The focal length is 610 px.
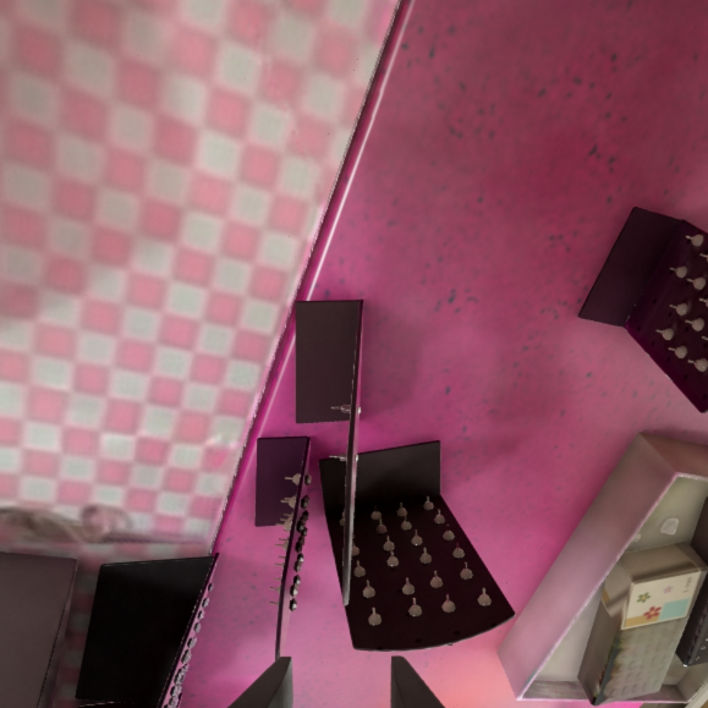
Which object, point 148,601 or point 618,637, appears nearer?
point 148,601

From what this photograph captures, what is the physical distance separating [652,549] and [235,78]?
1.034 ft

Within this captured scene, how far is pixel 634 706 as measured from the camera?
1.536 feet

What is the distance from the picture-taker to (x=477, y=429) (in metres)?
0.299

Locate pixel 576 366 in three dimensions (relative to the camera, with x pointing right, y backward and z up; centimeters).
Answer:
(10.7, -29.0, -0.6)

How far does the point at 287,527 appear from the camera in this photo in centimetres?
23.9

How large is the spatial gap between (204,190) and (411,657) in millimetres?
313

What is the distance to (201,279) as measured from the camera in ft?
0.775

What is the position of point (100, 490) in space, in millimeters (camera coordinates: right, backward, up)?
(-115, -279, -62)

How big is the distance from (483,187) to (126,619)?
0.276 meters

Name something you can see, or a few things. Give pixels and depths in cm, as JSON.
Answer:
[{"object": "large black stud display", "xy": [120, 643], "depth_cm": 32.6}, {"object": "rectangular case", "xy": [654, 593], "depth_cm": 32.5}, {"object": "black earring display stand", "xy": [324, 351], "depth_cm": 25.9}]

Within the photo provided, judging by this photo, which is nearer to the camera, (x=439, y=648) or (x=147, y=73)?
(x=147, y=73)

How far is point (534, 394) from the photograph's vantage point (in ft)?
0.965

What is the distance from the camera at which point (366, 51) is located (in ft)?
0.673

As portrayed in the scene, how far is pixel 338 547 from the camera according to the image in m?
0.278

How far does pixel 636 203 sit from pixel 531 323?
0.216 ft

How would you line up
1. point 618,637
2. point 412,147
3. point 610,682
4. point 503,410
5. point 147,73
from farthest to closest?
point 610,682 → point 618,637 → point 503,410 → point 412,147 → point 147,73

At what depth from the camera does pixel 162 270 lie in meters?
0.232
